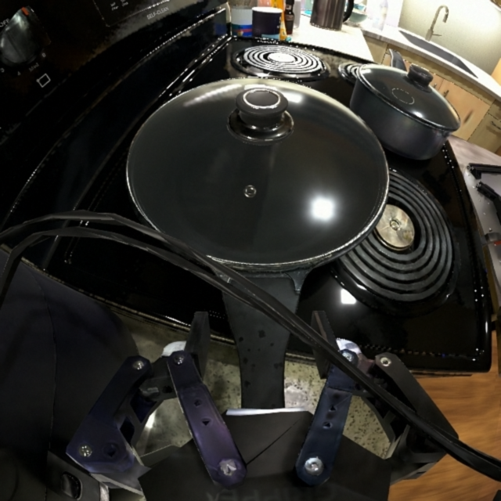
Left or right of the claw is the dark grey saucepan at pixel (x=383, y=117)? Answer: right
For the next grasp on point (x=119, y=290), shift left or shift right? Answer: left
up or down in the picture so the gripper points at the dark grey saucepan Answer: up
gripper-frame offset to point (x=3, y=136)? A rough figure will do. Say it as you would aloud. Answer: left by twenty-two centimetres, up by fourteen centimetres and forward by three centimetres
